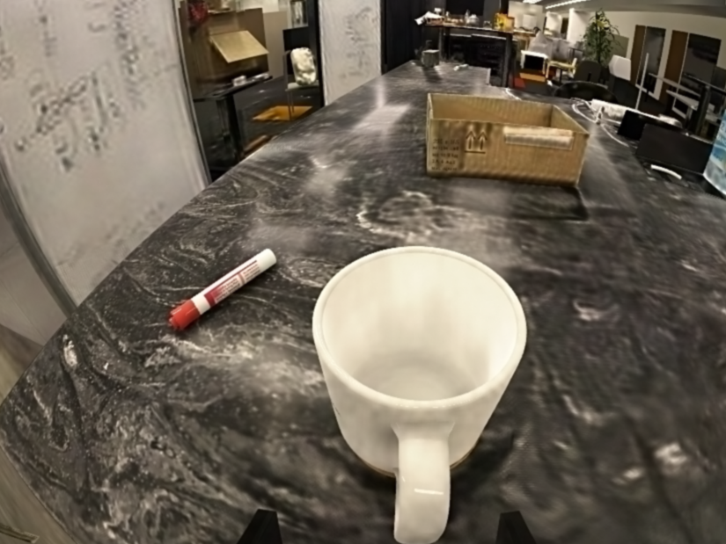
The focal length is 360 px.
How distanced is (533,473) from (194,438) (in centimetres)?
22.8

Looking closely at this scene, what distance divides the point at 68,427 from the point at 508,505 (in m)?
0.340

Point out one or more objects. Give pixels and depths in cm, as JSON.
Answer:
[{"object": "brown cardboard box", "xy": [543, 145], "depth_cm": 42.0}, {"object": "white mug", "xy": [399, 367], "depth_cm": 22.6}]

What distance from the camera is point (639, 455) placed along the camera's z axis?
0.171 metres

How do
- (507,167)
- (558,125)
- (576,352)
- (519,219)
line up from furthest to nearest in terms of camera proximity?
(558,125)
(507,167)
(519,219)
(576,352)

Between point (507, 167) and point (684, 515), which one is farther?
point (507, 167)

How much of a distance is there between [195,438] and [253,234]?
24.2cm

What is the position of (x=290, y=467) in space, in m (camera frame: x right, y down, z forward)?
(-0.048, 0.124, 0.200)

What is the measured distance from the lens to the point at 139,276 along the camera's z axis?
354 millimetres

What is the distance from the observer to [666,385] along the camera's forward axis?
0.205 m

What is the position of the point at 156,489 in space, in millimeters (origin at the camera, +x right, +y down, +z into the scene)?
(-144, 146, 183)

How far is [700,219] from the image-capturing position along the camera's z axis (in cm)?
38.3

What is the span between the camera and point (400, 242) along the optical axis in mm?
368

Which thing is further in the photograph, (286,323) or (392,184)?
(392,184)

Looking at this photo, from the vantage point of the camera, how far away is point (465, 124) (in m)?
0.422

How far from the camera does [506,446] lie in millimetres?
198

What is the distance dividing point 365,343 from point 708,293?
0.396 m

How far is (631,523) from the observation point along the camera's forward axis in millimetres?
138
